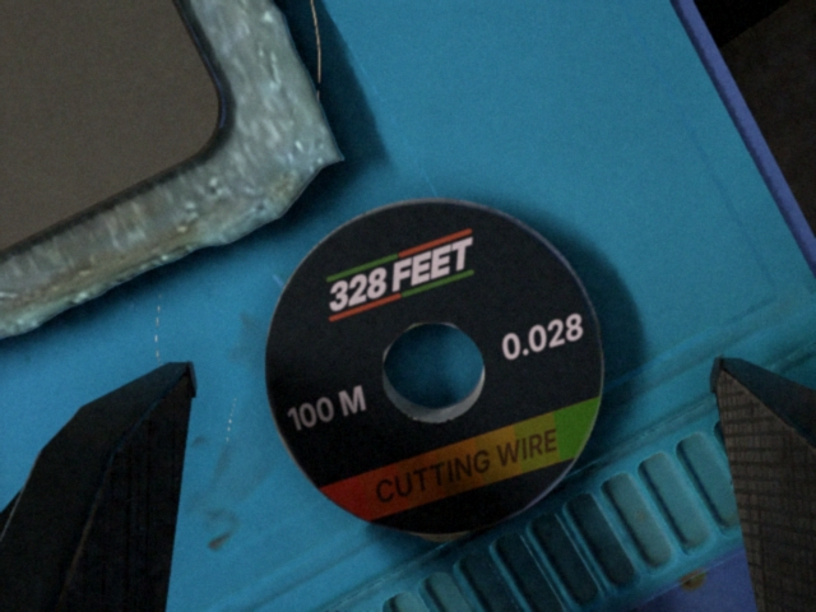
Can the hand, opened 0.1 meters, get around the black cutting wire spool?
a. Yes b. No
a.
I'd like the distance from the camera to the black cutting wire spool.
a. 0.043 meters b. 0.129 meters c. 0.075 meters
b.
